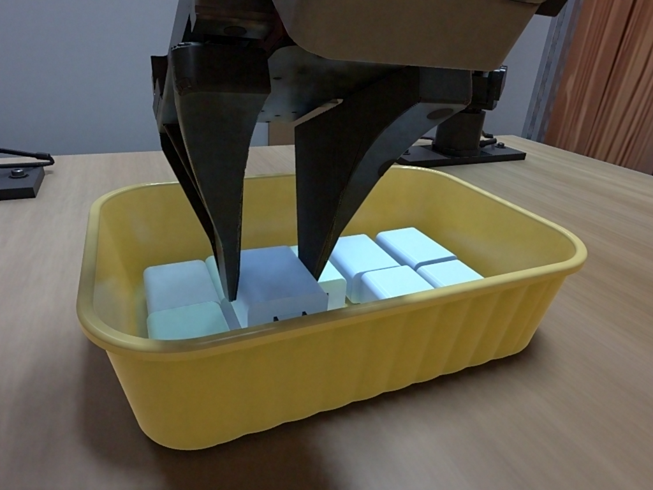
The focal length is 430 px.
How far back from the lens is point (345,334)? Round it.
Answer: 6in
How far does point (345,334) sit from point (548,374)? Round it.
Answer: 5in
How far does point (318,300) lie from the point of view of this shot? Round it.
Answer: 7in
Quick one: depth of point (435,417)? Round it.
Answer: 8in
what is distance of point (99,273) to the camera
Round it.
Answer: 7in
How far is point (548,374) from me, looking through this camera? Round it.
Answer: 9in
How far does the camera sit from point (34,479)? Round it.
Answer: 6in
